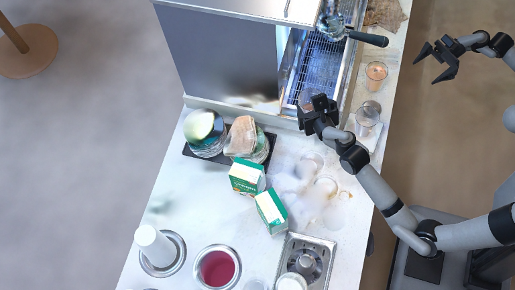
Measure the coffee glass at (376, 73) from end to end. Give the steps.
True span ≈ 10.8 cm
Edges: (376, 61), (376, 91)
Span in the image = 91 − 61 = 30 px
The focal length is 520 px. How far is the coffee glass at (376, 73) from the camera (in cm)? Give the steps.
Depth = focal length × true span ÷ span in the image = 520 × 10.8 ÷ 30 = 187.2 cm
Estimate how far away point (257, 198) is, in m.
1.536
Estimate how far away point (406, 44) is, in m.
2.944
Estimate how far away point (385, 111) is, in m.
1.811
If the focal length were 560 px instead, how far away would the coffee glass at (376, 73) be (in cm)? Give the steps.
Depth = focal length × true span ÷ span in the image = 560 × 10.8 ÷ 30 = 201.6 cm
